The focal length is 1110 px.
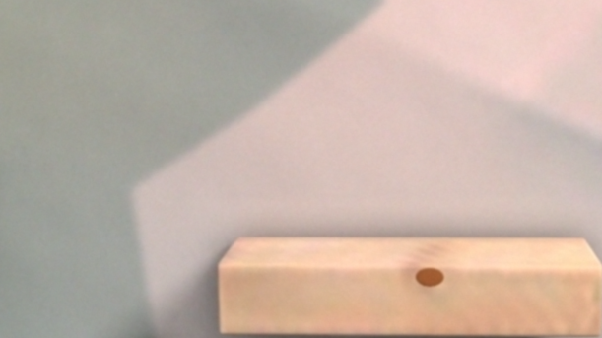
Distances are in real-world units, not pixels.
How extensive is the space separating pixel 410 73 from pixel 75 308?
91 mm

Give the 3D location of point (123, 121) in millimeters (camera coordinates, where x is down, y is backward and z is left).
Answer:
(-10, -242, 38)

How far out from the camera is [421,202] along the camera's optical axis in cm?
23.8

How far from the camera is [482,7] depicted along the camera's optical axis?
0.757 feet

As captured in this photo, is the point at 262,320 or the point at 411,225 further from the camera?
the point at 411,225

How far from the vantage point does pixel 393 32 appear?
0.23 meters

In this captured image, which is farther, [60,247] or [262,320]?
[60,247]

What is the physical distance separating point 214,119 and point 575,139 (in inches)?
3.04

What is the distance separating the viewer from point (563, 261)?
0.701 ft

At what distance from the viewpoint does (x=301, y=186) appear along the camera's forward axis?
24.1 cm

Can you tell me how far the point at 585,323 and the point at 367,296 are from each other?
4.3cm

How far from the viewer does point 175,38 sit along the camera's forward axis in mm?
238

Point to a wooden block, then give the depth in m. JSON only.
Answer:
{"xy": [274, 301], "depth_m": 0.218}

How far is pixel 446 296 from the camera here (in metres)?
0.21

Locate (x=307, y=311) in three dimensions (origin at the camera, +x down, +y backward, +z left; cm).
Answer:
(2.8, -21.8, -0.1)

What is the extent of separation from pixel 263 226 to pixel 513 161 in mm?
56

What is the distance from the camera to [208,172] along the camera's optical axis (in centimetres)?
24.2
